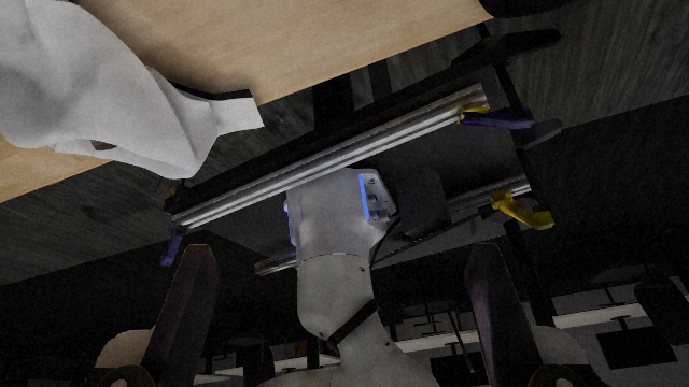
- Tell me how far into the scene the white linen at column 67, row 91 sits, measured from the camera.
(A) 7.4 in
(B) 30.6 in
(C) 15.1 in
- C
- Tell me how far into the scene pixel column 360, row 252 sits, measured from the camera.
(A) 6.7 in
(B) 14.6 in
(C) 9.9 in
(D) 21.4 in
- D
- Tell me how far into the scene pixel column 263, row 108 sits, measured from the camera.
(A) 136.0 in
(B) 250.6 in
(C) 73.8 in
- C
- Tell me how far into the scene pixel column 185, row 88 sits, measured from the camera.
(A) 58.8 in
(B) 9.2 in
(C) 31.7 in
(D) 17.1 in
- D
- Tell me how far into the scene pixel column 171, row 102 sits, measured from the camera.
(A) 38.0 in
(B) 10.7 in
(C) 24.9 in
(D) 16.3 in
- D
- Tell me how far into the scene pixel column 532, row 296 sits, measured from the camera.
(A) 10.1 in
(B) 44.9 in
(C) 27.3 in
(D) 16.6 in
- C
